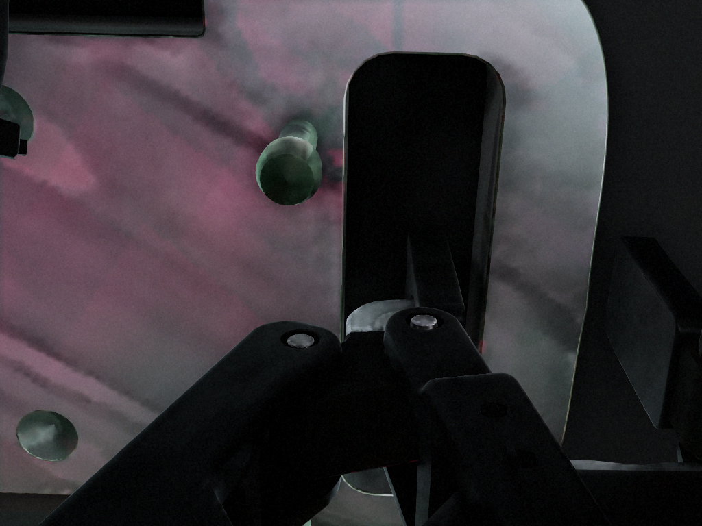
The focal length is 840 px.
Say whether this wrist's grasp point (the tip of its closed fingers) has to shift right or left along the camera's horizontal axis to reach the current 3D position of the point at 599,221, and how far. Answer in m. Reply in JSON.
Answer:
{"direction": "right", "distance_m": 0.019}

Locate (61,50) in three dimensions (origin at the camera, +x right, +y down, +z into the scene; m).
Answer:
(-0.051, -0.037, 0.147)

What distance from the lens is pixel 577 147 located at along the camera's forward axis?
0.152 m

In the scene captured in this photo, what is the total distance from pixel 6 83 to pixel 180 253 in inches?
1.72

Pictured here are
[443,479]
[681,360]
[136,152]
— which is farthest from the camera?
[136,152]

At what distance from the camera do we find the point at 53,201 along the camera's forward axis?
0.159 meters

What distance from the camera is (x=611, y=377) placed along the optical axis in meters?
0.199

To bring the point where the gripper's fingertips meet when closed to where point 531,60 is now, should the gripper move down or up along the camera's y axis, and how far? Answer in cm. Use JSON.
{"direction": "up", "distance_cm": 3.8}

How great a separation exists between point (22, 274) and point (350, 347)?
75 millimetres

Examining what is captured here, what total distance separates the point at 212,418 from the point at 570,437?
0.128m

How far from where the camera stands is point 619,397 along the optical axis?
7.93 inches

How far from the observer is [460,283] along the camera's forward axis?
0.190m

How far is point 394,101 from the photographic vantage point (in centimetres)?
17.3

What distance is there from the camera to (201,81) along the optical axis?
0.149 m

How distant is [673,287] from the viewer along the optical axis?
143mm

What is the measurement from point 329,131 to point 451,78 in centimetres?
3.4

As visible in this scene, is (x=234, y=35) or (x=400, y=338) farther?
(x=234, y=35)

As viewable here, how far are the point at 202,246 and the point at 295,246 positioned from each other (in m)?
0.018

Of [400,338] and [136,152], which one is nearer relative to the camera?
[400,338]

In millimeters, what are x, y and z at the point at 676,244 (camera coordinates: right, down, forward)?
(72, -4, 185)

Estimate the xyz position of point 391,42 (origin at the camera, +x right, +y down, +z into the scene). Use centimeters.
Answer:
(0.7, -3.8, 14.5)

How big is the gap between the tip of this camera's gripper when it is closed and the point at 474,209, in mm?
20

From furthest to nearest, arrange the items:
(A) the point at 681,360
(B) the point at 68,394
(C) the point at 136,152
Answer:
(B) the point at 68,394, (C) the point at 136,152, (A) the point at 681,360

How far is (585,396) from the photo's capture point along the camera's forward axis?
0.201 meters

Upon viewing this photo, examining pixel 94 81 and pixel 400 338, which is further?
pixel 94 81

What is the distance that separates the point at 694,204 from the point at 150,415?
0.412 ft

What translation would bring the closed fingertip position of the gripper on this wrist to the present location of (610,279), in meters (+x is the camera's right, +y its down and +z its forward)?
(0.023, 0.001, 0.017)
